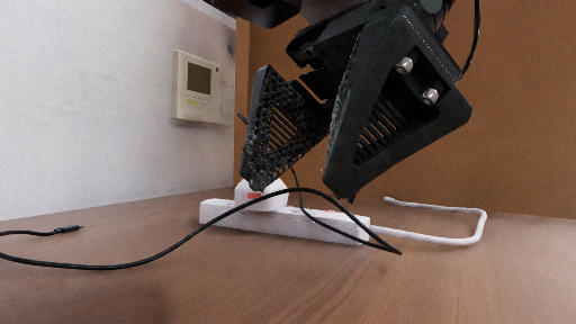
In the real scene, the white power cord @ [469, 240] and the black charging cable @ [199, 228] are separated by 12 inches, point to point.
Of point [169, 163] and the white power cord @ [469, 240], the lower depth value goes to the white power cord @ [469, 240].
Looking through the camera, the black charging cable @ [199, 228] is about 14 inches away.
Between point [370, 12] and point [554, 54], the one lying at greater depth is point [554, 54].
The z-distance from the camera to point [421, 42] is 7 inches.
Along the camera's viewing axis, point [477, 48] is 31 inches out.
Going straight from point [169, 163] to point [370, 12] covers 24 inches.
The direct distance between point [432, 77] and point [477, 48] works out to 26 inches.
